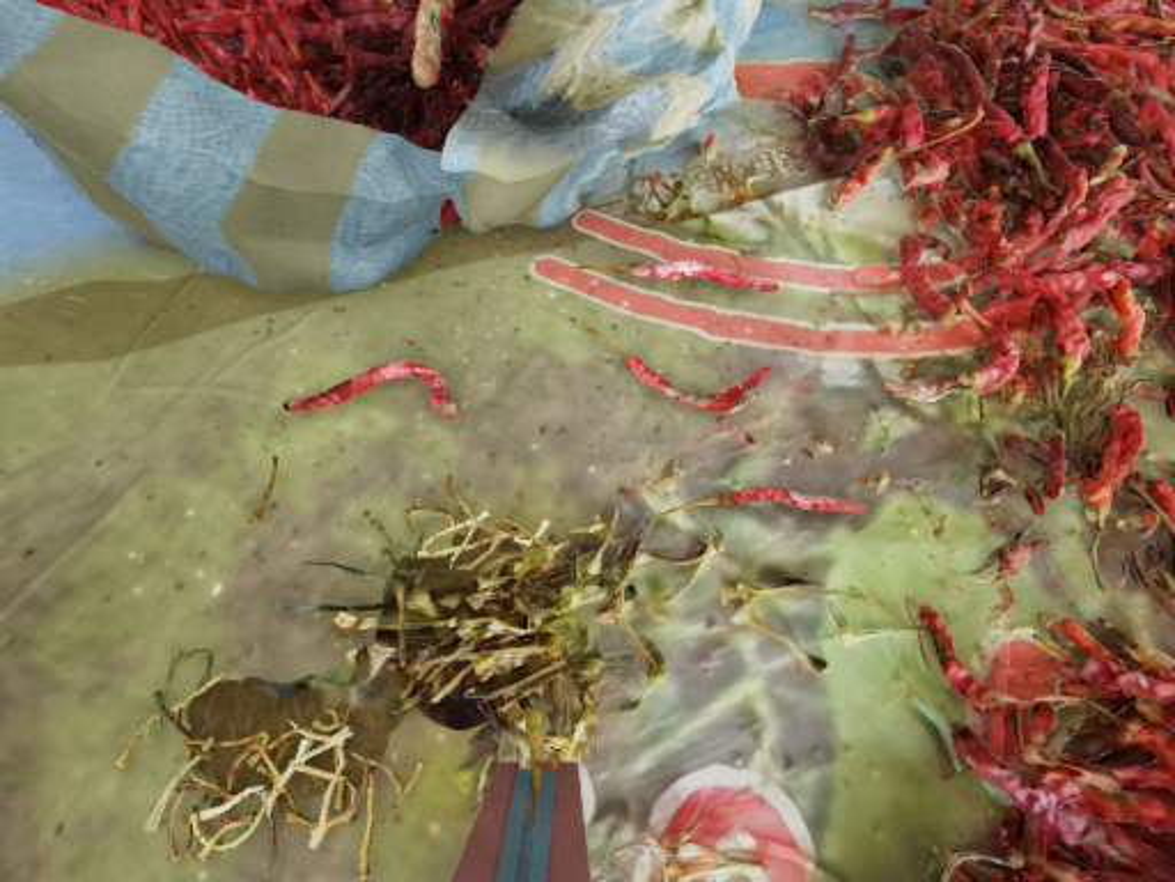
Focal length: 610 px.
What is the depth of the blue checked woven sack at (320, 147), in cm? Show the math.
Real span ≈ 36.6 cm
Edge pixels: (39, 147), (678, 147)
Apparent span = 678 − 39 = 639 px
Distance = focal length × real span / apparent span = 610 × 36.6 / 639 = 34.9 cm
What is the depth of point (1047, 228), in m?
0.365
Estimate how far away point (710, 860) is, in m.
0.230
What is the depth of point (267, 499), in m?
0.305
